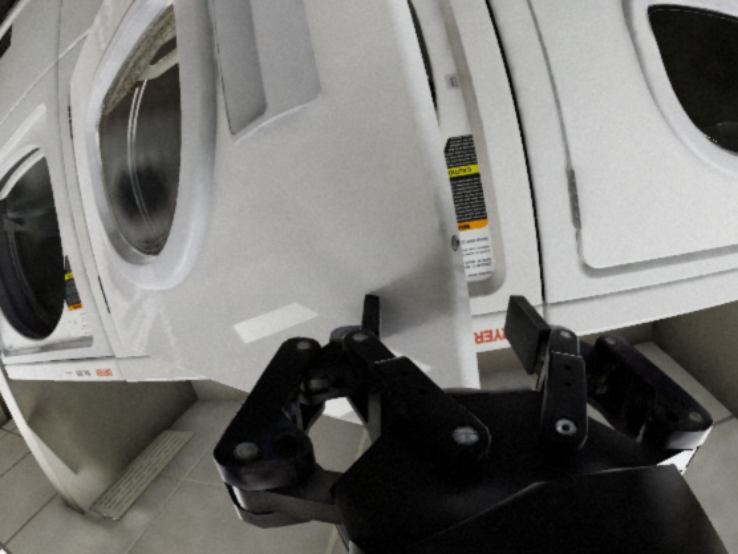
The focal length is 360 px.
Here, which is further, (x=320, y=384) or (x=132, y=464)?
(x=132, y=464)

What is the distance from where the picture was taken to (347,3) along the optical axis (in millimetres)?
121

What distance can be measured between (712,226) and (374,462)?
0.503 meters

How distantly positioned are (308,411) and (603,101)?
0.413m

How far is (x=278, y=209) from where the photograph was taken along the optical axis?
0.179 metres

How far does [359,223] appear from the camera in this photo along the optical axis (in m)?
0.153

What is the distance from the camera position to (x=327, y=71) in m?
0.138

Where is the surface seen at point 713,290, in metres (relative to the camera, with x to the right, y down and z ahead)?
(0.455, 0.013, 0.326)

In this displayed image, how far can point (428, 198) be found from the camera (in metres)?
0.131

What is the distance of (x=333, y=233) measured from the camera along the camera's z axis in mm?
163

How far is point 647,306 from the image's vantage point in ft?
1.157

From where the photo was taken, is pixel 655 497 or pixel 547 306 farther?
pixel 547 306

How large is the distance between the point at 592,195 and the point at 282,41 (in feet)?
1.138

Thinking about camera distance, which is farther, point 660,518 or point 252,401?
point 252,401

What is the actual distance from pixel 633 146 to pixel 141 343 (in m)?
0.653

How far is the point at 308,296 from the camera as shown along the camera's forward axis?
0.185 metres

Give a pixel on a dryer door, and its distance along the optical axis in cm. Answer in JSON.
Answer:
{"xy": [689, 27], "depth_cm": 24.9}

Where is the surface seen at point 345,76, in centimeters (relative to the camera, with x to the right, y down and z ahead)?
(-1.0, -8.2, 13.4)
